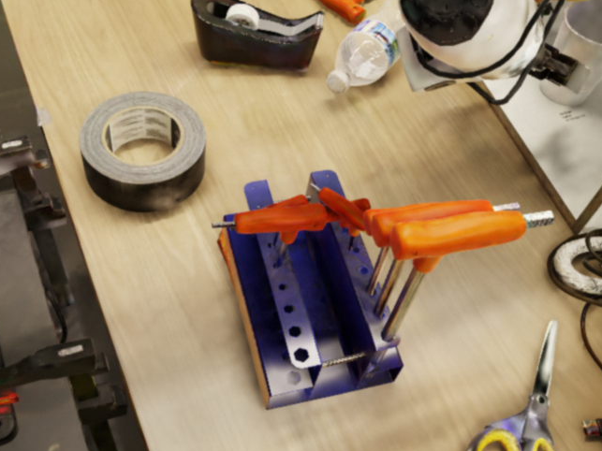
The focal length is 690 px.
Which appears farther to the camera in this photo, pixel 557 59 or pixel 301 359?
pixel 557 59

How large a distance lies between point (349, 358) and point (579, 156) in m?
0.41

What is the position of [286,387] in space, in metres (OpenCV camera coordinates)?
(-0.012, 0.138, 0.592)

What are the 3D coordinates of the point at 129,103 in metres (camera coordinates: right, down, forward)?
(-0.183, -0.130, 0.735)

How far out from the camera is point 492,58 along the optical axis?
0.54 metres

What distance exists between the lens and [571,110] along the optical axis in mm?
858

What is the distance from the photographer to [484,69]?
22.77 inches

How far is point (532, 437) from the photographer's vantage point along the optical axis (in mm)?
613

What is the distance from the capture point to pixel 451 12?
1.598 feet

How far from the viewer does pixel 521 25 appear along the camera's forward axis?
533 millimetres

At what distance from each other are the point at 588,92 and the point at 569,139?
0.07 meters

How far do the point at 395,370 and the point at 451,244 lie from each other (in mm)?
224

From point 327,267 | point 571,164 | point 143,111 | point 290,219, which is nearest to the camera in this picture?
point 290,219

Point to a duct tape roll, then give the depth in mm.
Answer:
(159,175), 685 mm

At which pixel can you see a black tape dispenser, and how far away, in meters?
[283,42], 0.826 meters

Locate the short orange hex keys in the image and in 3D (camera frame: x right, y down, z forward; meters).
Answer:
[313,211], at (0.010, -0.011, 0.551)

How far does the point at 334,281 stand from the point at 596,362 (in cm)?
26.7

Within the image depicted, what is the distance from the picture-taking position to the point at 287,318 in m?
0.58

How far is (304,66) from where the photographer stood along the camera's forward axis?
0.86 metres

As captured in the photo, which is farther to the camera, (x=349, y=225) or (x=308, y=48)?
(x=308, y=48)
